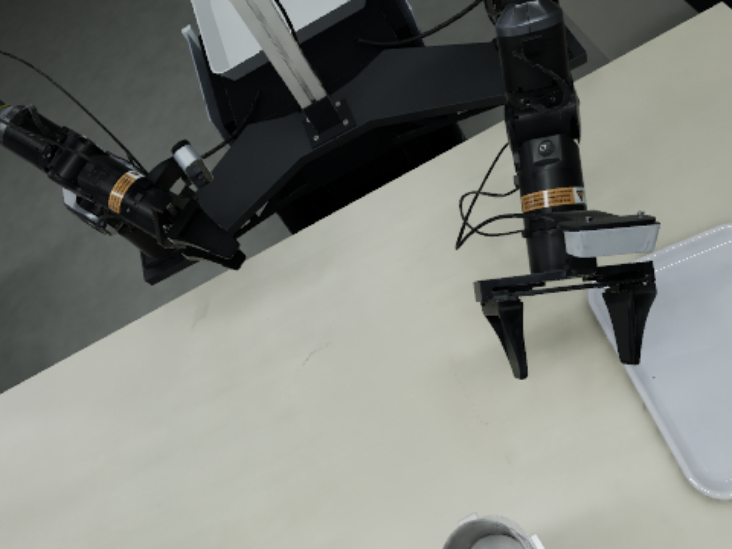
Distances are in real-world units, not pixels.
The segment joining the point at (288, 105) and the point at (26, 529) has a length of 73.9 centimetres.
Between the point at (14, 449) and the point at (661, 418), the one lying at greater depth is the point at (14, 449).
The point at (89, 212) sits 80.2 centimetres from the camera.
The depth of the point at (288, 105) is 101.7 centimetres.
